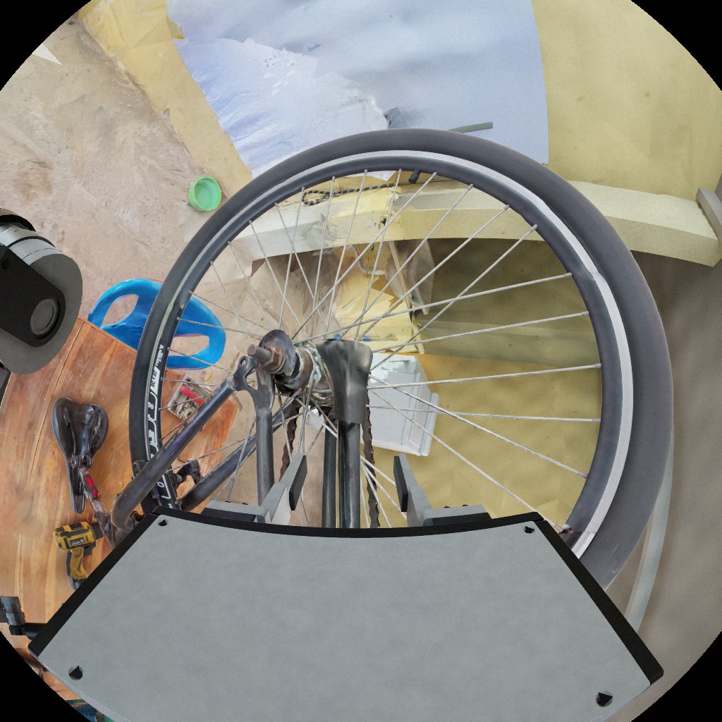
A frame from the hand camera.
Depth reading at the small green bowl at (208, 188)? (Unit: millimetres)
Somewhere near 1518 mm.
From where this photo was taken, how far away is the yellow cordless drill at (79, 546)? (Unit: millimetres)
Roughly 415 mm.
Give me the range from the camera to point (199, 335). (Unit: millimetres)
Roughly 845 mm from the viewpoint.
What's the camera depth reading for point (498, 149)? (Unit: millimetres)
That's 253 mm.
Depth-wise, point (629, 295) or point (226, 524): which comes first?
Point (226, 524), by the look of it.
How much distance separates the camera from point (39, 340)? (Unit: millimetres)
Depth: 122 mm.
